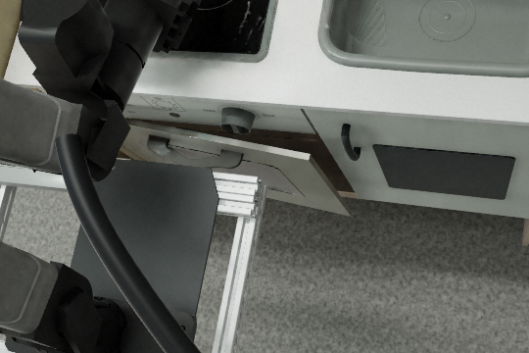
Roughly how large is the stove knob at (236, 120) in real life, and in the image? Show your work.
True size: about 3.8 cm
Opposite edges: (220, 117), (253, 123)
Size in the image = sqrt((253 - 220)^2 + (123 - 117)^2) = 34 px
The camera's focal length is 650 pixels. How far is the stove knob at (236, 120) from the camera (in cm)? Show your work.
Distance from the camera = focal length * true size / size in the image = 650 * 3.8 / 34 = 72.6 cm
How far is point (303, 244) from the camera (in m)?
1.33
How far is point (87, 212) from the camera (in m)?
0.28
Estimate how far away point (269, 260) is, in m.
1.34
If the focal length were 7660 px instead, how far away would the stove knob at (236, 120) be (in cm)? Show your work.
Distance from the camera = focal length * true size / size in the image = 7660 * 3.8 / 34 = 856.1 cm
